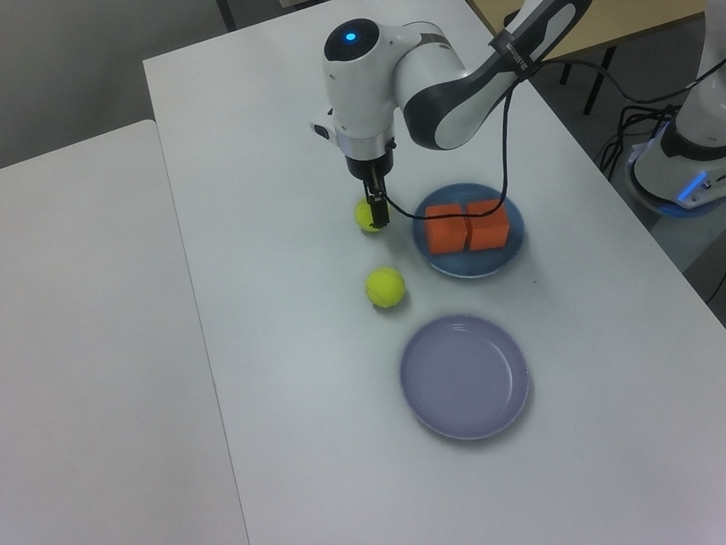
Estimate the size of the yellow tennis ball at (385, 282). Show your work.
True size ≈ 6.8 cm
Edge pixels: (385, 266), (385, 307)
Apparent size = 307 - 266 = 41 px
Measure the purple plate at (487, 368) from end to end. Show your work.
True size ≈ 20.0 cm
Edge pixels: (398, 376), (529, 376)
Apparent size = 529 - 398 = 131 px
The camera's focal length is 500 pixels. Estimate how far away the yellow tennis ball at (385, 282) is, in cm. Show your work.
Depth = focal length * true size / apparent size = 500 * 6.8 / 41 = 82.9 cm
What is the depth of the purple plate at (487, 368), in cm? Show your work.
Depth = focal length * true size / apparent size = 500 * 20.0 / 131 = 76.3 cm
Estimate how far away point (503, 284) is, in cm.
87.3
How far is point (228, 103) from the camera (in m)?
1.155
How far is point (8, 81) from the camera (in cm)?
128.5
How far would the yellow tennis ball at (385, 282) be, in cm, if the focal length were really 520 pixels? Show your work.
Depth = focal length * true size / apparent size = 520 * 6.8 / 41 = 86.2 cm
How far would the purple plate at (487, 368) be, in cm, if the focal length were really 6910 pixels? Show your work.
Depth = focal length * true size / apparent size = 6910 * 20.0 / 131 = 1055.0 cm
